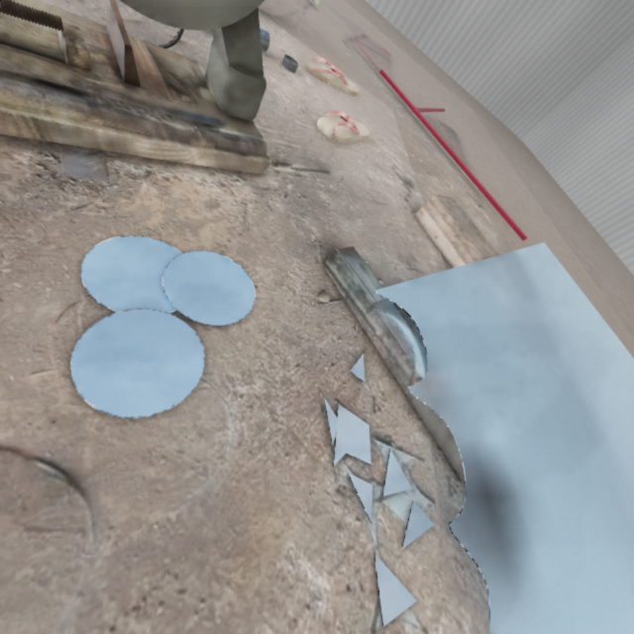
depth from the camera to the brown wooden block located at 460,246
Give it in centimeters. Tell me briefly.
Its depth is about 76.4 cm.
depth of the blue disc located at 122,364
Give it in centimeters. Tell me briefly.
Its depth is about 28.3 cm.
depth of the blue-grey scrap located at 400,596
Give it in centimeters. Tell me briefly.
Its depth is about 30.1 cm.
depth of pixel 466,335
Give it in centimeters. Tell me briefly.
Its depth is about 48.8 cm.
